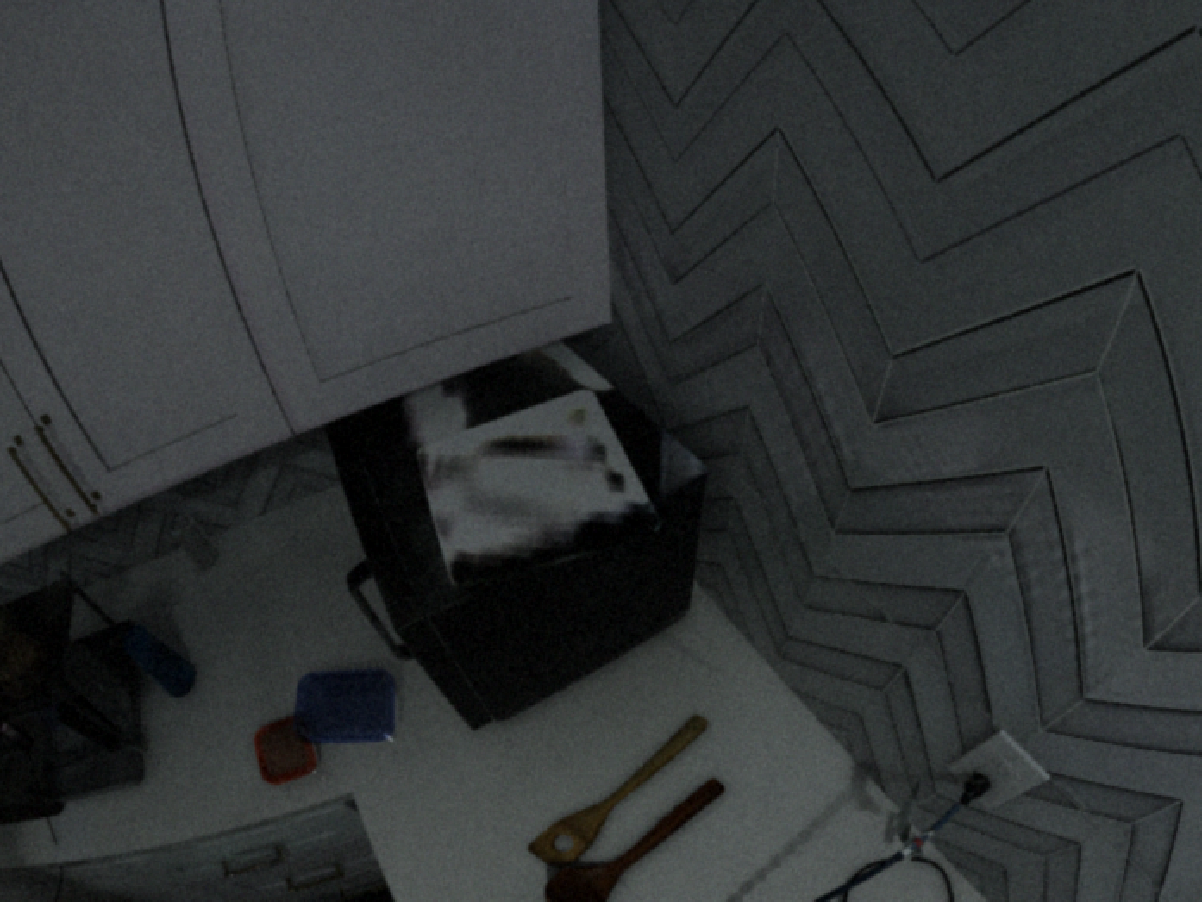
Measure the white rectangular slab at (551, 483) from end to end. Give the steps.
True size ≈ 21.4 cm
Edge pixels: (434, 522), (627, 458)
Apparent size = sqrt((627 - 434)^2 + (522 - 458)^2) = 203 px
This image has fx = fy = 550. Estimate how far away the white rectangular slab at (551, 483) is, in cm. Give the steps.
Depth = focal length * true size / apparent size = 550 * 21.4 / 203 = 58.0 cm
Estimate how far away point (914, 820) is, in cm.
51.4
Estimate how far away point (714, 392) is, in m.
0.638
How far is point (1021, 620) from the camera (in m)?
0.336
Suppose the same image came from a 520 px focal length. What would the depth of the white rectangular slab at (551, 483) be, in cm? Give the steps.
Depth = focal length * true size / apparent size = 520 * 21.4 / 203 = 54.8 cm
